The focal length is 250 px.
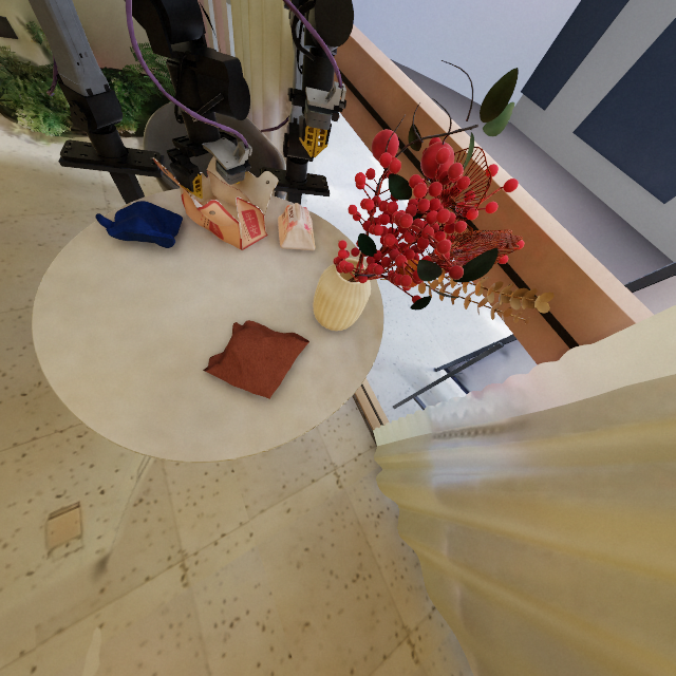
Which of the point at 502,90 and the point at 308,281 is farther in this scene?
the point at 308,281

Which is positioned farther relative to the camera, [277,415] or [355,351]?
[355,351]

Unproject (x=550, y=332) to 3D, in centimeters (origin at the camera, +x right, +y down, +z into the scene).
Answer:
(37.4, -1.0, 44.2)

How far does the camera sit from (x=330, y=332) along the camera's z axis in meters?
0.57

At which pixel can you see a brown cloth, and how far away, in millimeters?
(249, 370), 457 millimeters

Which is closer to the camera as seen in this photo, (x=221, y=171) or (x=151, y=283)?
(x=221, y=171)

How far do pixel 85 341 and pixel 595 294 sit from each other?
2.754ft

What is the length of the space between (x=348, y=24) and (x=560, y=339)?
586 millimetres

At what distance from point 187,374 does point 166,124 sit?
37.95 inches

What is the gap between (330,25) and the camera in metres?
0.36

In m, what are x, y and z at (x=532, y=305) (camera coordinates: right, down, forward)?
(0.234, -0.039, 0.302)

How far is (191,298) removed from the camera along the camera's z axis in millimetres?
532

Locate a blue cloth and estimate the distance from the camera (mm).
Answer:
(148,229), 520 mm

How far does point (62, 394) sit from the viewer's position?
1.321 feet

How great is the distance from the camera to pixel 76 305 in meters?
0.47

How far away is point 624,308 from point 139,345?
78.3 cm

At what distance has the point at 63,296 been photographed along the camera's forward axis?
472 millimetres

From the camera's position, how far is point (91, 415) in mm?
399

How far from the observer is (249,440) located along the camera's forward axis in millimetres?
436
